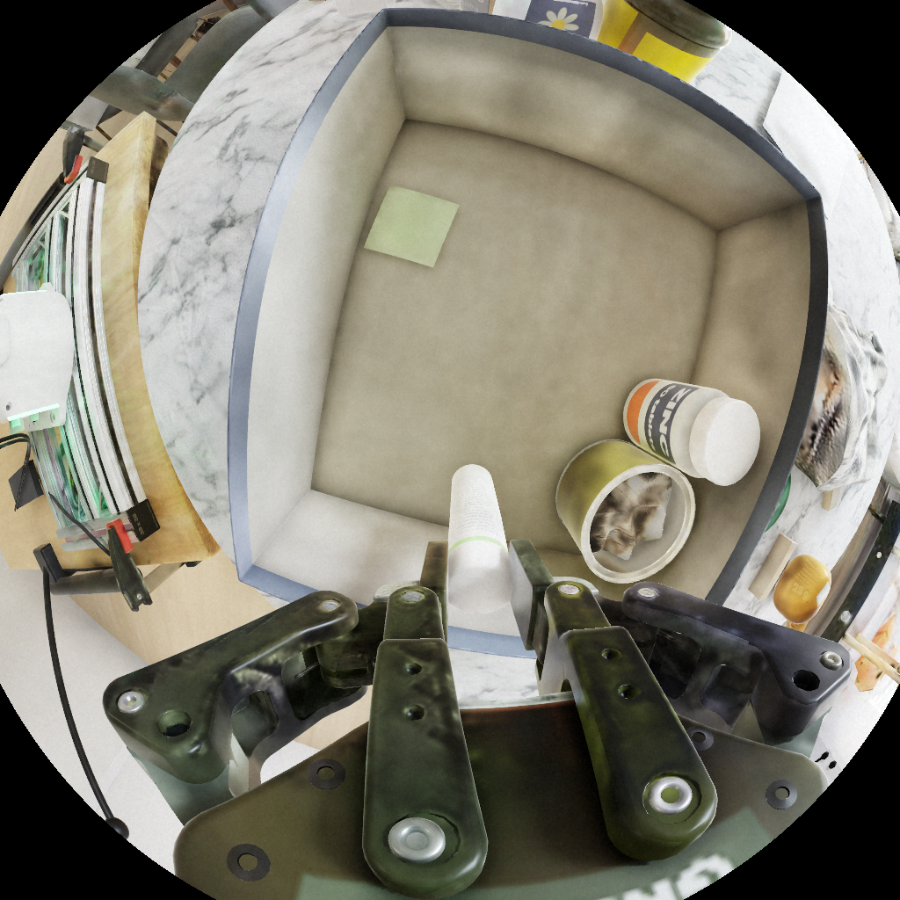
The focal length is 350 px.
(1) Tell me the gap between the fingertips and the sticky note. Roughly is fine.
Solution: Around 20 cm.
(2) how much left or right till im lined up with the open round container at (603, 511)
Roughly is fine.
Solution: Right 9 cm.
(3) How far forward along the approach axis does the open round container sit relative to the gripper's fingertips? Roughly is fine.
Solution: Around 9 cm.
